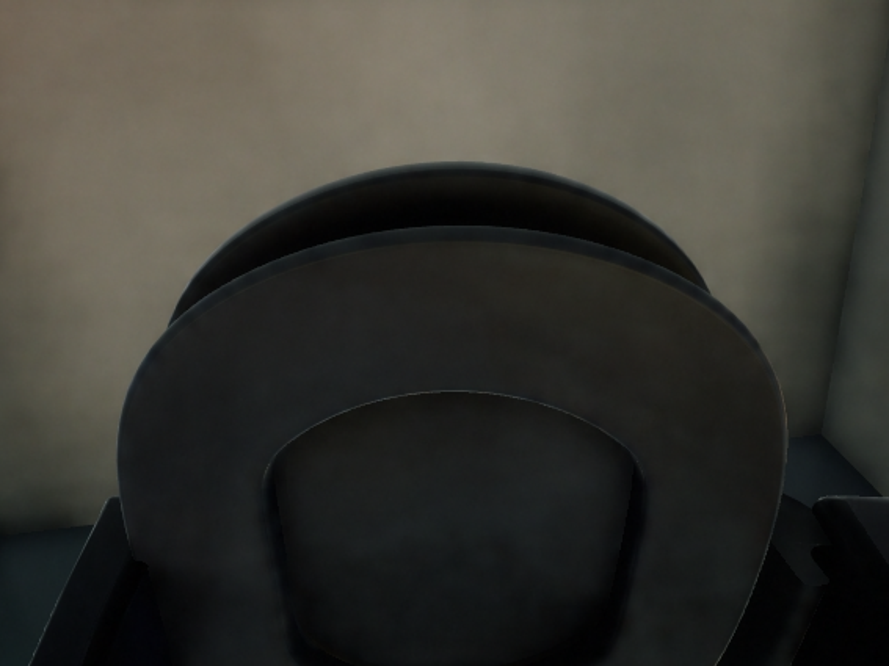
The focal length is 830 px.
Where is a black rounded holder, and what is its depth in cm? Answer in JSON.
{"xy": [341, 527], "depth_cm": 7.3}
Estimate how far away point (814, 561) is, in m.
0.074
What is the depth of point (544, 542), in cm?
7.3
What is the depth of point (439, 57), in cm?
18.6
